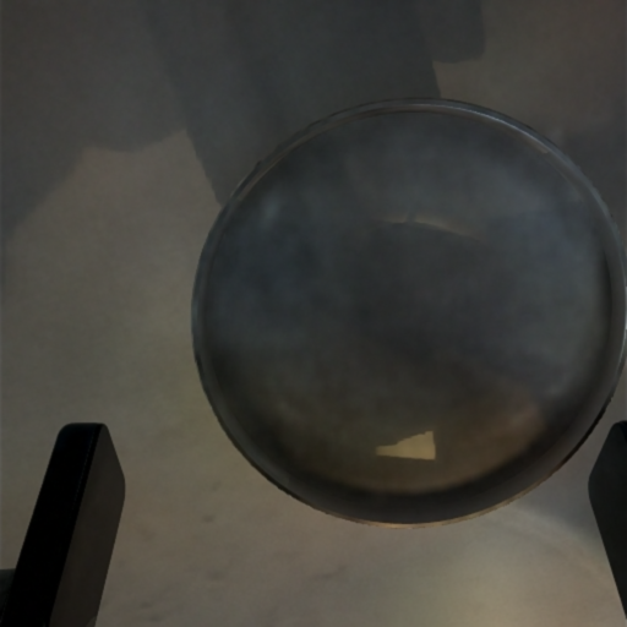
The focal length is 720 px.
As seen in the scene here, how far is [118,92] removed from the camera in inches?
8.73

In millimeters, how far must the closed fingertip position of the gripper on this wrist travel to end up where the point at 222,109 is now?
120

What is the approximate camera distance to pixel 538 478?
0.130m

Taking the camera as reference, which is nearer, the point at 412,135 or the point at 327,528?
the point at 412,135

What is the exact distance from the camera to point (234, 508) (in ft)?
0.826

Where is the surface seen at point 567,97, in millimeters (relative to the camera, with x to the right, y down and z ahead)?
(78, -67, 223)

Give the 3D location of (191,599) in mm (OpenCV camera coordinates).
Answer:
(-44, 102, 259)

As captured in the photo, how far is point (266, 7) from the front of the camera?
0.712 feet

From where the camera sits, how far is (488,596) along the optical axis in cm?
26.0

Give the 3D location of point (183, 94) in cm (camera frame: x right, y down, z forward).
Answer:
(-4.0, -6.7, 22.2)

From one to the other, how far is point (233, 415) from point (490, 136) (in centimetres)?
6.6

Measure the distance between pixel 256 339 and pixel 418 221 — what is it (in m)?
0.035

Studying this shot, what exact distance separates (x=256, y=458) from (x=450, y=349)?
1.55 inches

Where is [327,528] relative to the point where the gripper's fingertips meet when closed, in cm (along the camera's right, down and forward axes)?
(-0.3, 6.0, 11.3)

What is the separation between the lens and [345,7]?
21.7 cm

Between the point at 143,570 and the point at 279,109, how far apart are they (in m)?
0.165

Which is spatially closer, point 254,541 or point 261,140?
point 261,140

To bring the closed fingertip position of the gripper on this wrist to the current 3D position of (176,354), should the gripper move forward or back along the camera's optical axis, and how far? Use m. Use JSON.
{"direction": "forward", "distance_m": 0.100}

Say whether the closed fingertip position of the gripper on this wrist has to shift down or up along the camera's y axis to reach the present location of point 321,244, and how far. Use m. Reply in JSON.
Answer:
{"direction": "up", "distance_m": 0.027}

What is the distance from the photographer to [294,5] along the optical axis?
217mm

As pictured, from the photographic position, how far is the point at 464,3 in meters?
0.217

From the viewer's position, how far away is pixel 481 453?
0.132 metres

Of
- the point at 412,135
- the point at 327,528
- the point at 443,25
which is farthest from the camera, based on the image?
the point at 327,528

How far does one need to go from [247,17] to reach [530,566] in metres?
0.207

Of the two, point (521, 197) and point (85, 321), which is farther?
point (85, 321)

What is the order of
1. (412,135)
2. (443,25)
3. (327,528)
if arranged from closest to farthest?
(412,135), (443,25), (327,528)

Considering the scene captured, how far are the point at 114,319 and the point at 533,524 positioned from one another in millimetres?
161
